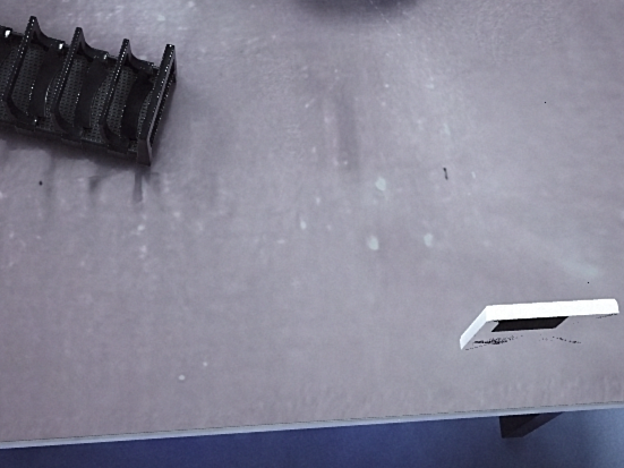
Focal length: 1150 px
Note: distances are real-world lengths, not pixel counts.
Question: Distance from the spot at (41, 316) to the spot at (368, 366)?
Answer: 1.2 ft.

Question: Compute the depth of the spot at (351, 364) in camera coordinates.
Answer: 4.1 ft.

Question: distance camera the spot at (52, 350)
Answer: 4.0 ft.

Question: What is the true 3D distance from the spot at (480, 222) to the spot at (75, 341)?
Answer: 1.5 ft.

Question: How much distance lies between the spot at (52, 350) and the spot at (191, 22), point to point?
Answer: 1.4 ft.

